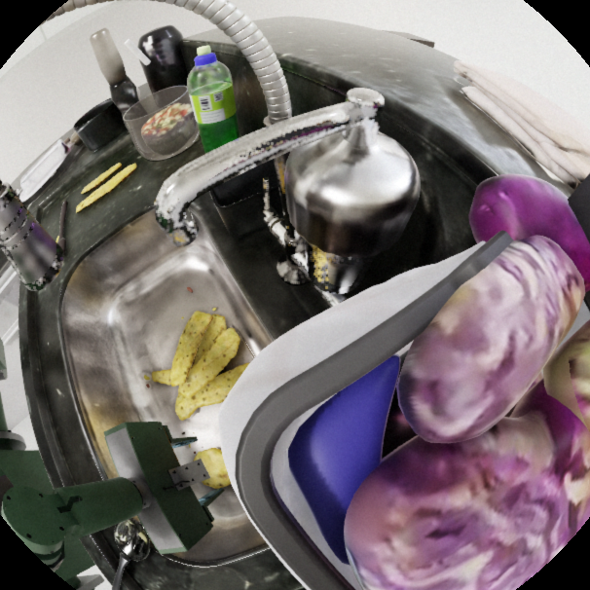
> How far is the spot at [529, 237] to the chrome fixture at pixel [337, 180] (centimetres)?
8.7 centimetres
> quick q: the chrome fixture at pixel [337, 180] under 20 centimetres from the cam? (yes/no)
yes
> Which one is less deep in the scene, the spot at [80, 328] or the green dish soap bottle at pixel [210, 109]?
the green dish soap bottle at pixel [210, 109]
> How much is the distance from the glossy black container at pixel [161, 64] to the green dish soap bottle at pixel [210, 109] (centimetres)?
44.1 centimetres
